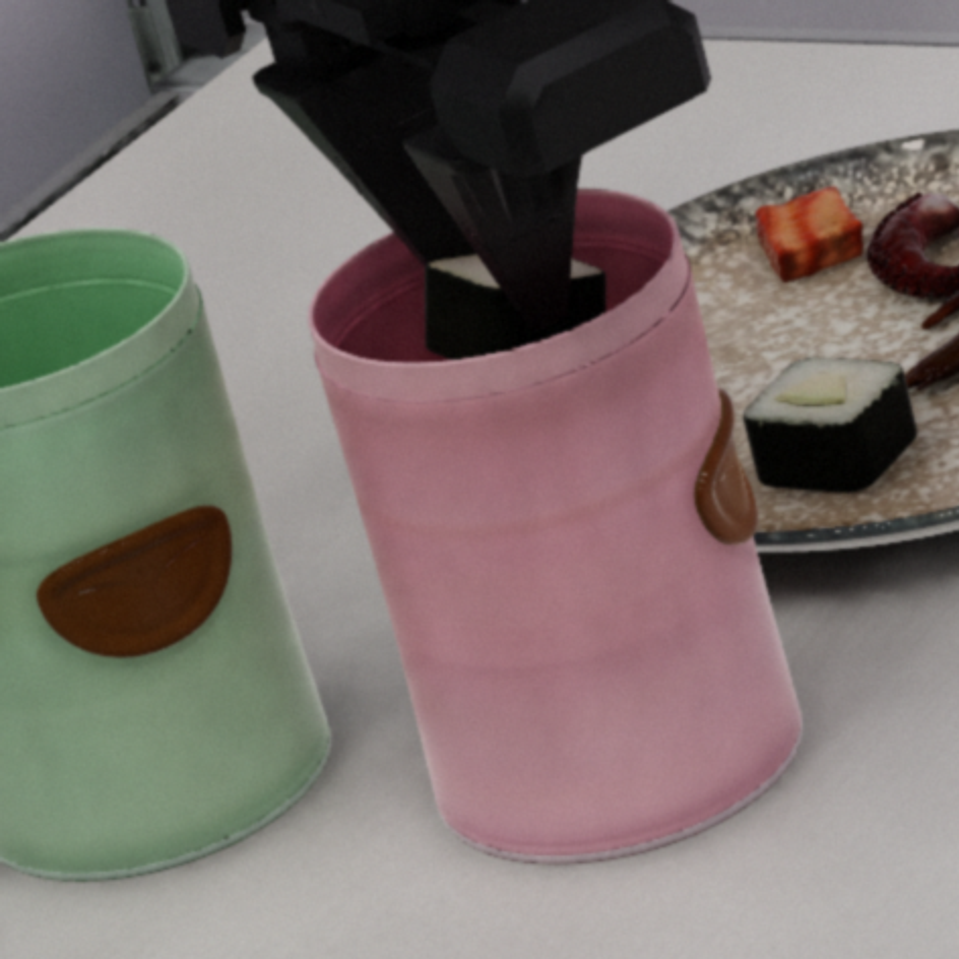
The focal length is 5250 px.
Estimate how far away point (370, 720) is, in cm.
154.9
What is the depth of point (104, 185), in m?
1.961
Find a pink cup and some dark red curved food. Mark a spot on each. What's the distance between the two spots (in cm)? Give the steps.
Pink cup: pixel (513, 492), depth ≈ 139.7 cm
Dark red curved food: pixel (905, 224), depth ≈ 170.5 cm
Difference across the image ≈ 14.8 cm
Depth difference = 170.5 - 139.7 = 30.8 cm
Total distance = √(difference across the image² + depth difference²) = √(14.8² + 30.8²) = 34.2 cm
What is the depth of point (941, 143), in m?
1.763
